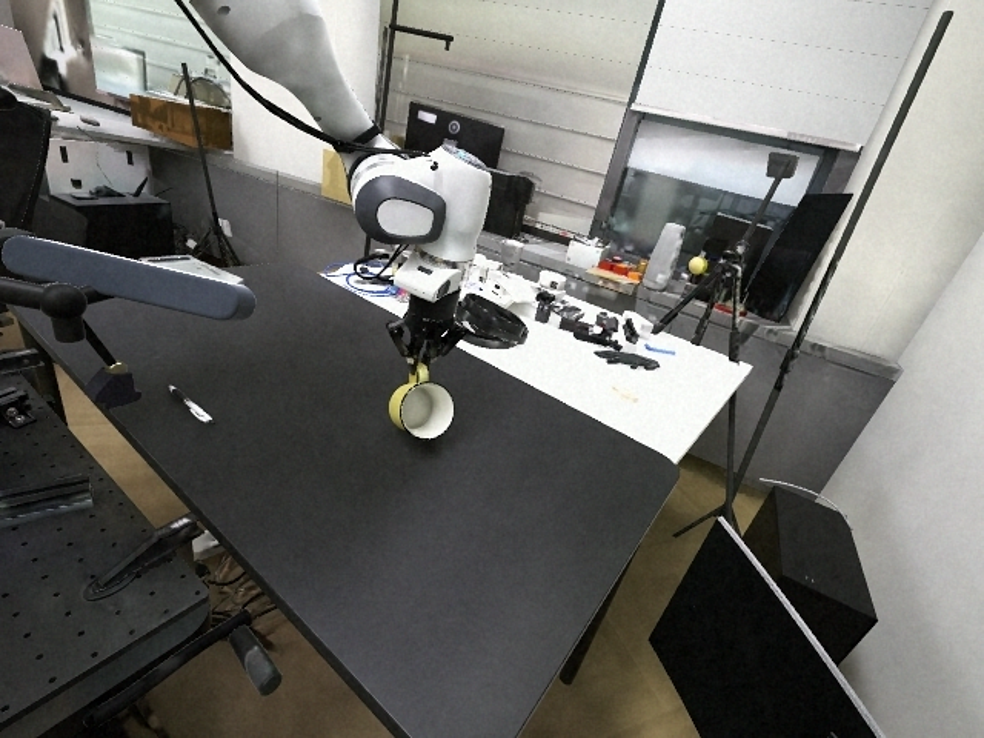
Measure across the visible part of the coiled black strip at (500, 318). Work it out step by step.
Actual size: about 19.3 cm
Edge pixels: (462, 299), (524, 330)
Apparent size = sqrt((524 - 462)^2 + (330 - 299)^2) = 69 px
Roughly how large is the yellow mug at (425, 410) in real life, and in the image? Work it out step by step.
Actual size: about 10.8 cm
Edge pixels: (401, 386), (445, 430)
Apparent size = sqrt((445 - 401)^2 + (430 - 386)^2) = 62 px
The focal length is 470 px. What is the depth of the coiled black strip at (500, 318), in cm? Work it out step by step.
Distance = focal length * actual size / apparent size = 470 * 19.3 / 69 = 131.5 cm
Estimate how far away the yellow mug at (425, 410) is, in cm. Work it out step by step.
Distance = focal length * actual size / apparent size = 470 * 10.8 / 62 = 81.9 cm
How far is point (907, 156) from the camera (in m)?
1.62
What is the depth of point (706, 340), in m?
2.02
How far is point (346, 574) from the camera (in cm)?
57.2
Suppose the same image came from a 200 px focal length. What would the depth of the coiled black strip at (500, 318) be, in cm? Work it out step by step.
Distance = focal length * actual size / apparent size = 200 * 19.3 / 69 = 55.9 cm
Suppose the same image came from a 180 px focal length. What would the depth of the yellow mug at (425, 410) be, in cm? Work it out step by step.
Distance = focal length * actual size / apparent size = 180 * 10.8 / 62 = 31.4 cm
